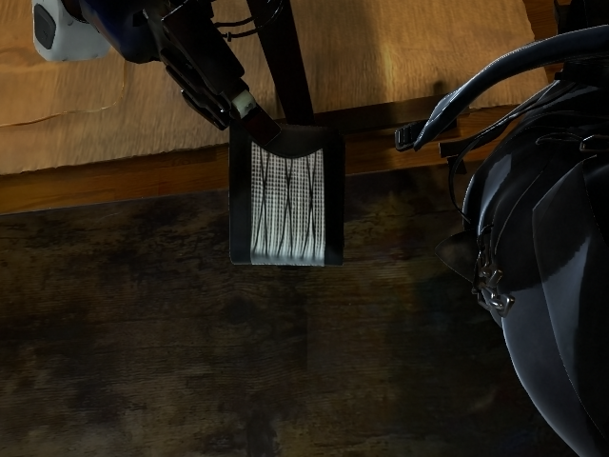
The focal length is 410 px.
Need depth of the spot at pixel (468, 85) from the camera. Measure in cm.
Somewhere near 31 cm.

Report the depth value at the spot at pixel (131, 42). Measure in cm.
It's about 32 cm away.

Need depth of the spot at pixel (341, 265) from the camera. Measure in cm.
Around 33 cm.

Compute the depth of the spot at pixel (89, 129) in camera coordinates. Measure in cm.
About 140 cm from the camera.

Tell me whether the spot at pixel (29, 42) is closer to the camera than the spot at pixel (465, 70).
No

Tell me the distance from the viewpoint to the spot at pixel (10, 89). Measure in cm.
149 cm.

